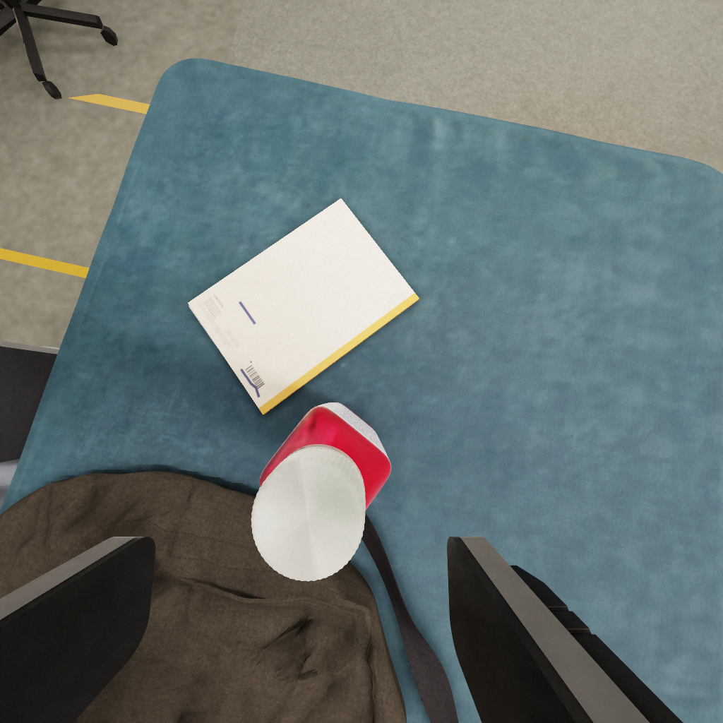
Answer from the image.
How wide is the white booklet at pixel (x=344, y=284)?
147 mm

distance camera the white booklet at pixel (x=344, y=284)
293 mm

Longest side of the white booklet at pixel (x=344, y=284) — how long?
206 mm

